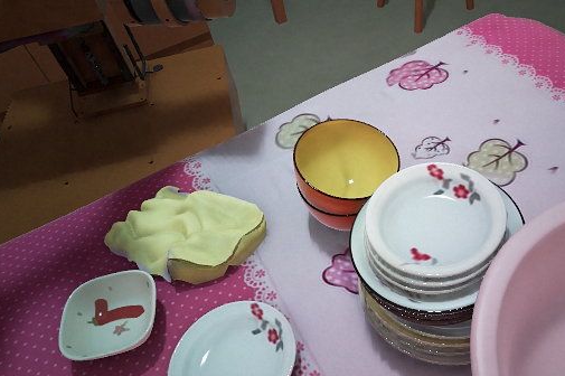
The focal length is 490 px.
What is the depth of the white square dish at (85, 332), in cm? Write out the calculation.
Actual span ≈ 10.5 cm
Opposite edges: (60, 327), (155, 303)
Apparent span = √((155 − 60)² + (327 − 303)²) = 98 px
Depth = focal length × actual span / apparent span = 490 × 10.5 / 98 = 52.5 cm
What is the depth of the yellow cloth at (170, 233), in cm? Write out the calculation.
Actual span ≈ 20.6 cm
Opposite edges: (111, 226), (259, 245)
Apparent span = √((259 − 111)² + (245 − 226)²) = 149 px
Depth = focal length × actual span / apparent span = 490 × 20.6 / 149 = 67.7 cm
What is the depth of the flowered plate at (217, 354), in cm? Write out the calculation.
Actual span ≈ 13.7 cm
Opposite edges: (173, 351), (296, 351)
Apparent span = 296 − 173 = 123 px
Depth = focal length × actual span / apparent span = 490 × 13.7 / 123 = 54.6 cm
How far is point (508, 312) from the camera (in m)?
0.426
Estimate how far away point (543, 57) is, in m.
0.800
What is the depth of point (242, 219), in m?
0.647
